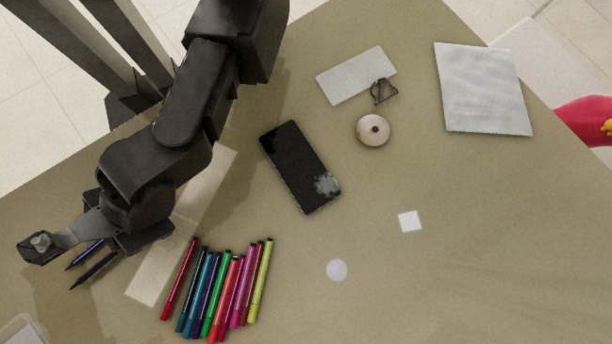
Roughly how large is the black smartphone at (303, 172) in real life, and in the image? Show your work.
True size ≈ 16.1 cm
Opposite edges: (275, 128), (324, 205)
Size in the image = √((324 − 275)² + (205 − 128)²) = 91 px
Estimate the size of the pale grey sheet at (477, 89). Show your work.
True size ≈ 15.9 cm
Opposite edges: (442, 95), (519, 83)
Size in the image = √((519 − 442)² + (95 − 83)²) = 78 px
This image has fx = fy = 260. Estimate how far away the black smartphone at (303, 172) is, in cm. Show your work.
Distance = focal length × true size ÷ size in the image = 260 × 16.1 ÷ 91 = 46.0 cm
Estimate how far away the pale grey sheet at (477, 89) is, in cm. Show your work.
Distance = focal length × true size ÷ size in the image = 260 × 15.9 ÷ 78 = 53.0 cm
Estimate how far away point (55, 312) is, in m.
0.396
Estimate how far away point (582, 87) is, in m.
0.838
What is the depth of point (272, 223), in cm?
44.0
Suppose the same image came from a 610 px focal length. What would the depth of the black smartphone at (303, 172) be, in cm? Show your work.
Distance = focal length × true size ÷ size in the image = 610 × 16.1 ÷ 91 = 107.9 cm
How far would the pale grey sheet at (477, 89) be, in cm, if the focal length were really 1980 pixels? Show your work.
Distance = focal length × true size ÷ size in the image = 1980 × 15.9 ÷ 78 = 403.6 cm
